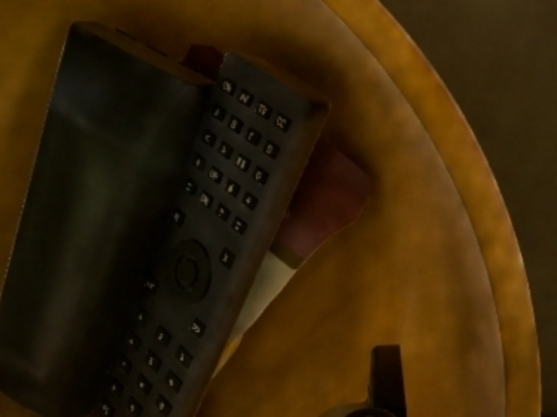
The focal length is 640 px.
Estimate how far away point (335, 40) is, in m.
0.193
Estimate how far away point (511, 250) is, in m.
0.137
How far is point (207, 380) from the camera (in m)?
0.250
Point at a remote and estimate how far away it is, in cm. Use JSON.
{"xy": [174, 364], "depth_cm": 24.7}
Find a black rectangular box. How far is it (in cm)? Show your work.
Position in the image: (128, 100)
Edge pixels: (24, 203), (153, 249)
Apparent size = sqrt((153 - 24)^2 + (249 - 203)^2) = 137 px
Actual size: about 4.9 cm
Depth = focal length * actual size / apparent size = 640 * 4.9 / 137 = 22.9 cm
